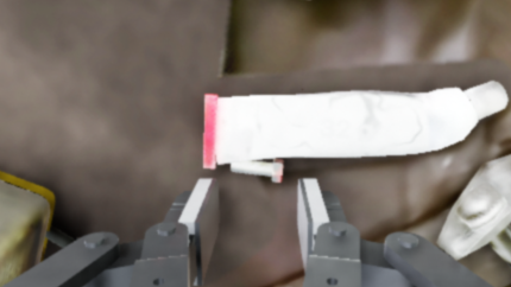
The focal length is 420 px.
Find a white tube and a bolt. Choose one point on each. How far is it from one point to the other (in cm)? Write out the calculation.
White tube: pixel (408, 128), depth ≈ 14.6 cm
Bolt: pixel (254, 168), depth ≈ 16.0 cm
Difference across the image ≈ 5.6 cm
Depth difference = 16.0 - 14.6 = 1.4 cm
Total distance = √(difference across the image² + depth difference²) = √(5.6² + 1.4²) = 5.8 cm
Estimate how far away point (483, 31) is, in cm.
15.4
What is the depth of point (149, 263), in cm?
9.6
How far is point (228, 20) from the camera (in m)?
0.15
